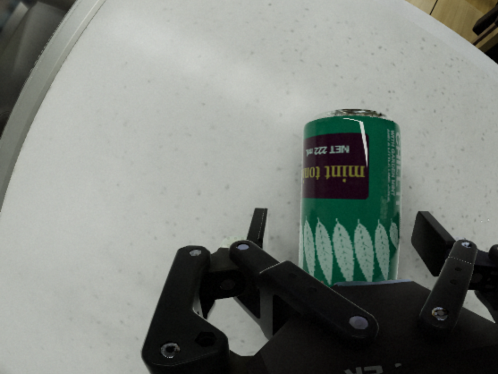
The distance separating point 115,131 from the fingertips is 7 inches.
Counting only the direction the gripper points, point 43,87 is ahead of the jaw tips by 2 inches.
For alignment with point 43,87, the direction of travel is left.
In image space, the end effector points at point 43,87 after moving up.
